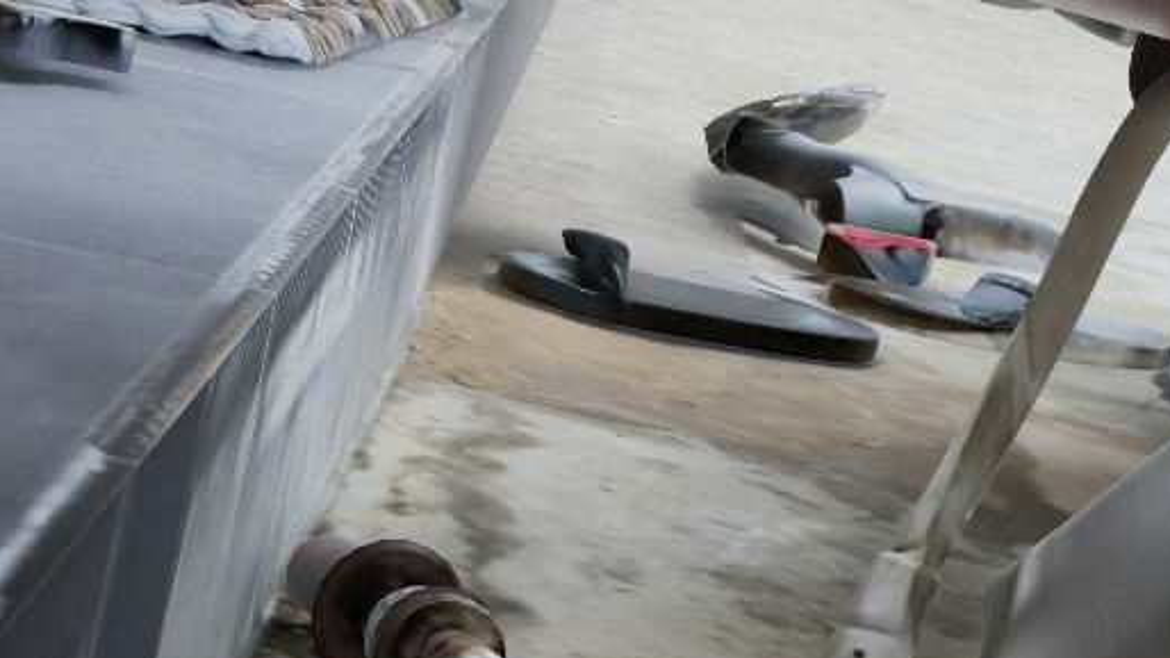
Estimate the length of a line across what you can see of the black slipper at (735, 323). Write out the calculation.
Actual size ≈ 23.8 cm
Edges: (523, 252), (857, 364)
Size in pixels = sqrt((857 - 523)^2 + (364 - 252)^2) = 352 px
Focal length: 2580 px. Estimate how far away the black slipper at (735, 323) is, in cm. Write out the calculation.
Depth = focal length * actual size / size in pixels = 2580 * 23.8 / 352 = 174.4 cm
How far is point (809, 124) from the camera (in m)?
2.152
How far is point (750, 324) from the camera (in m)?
1.706
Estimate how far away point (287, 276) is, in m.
0.802
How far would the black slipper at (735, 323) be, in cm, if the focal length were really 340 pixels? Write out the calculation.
Depth = focal length * actual size / size in pixels = 340 * 23.8 / 352 = 23.0 cm
